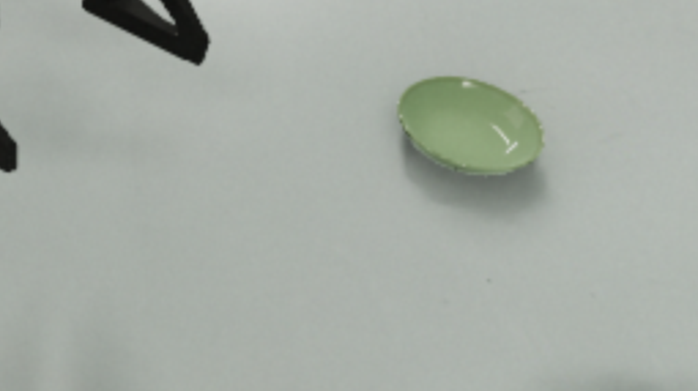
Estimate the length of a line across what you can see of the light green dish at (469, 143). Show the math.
Actual span ≈ 9.6 cm
Opposite edges: (403, 125), (541, 125)
Span in pixels = 541 - 403 = 138 px
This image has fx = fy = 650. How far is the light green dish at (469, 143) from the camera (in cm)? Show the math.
Distance = focal length * actual span / span in pixels = 650 * 9.6 / 138 = 45.2 cm
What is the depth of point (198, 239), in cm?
37.7
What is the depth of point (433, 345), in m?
0.34
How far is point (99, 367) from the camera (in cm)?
31.4
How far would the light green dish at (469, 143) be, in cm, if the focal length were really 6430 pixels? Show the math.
Distance = focal length * actual span / span in pixels = 6430 * 9.6 / 138 = 447.3 cm
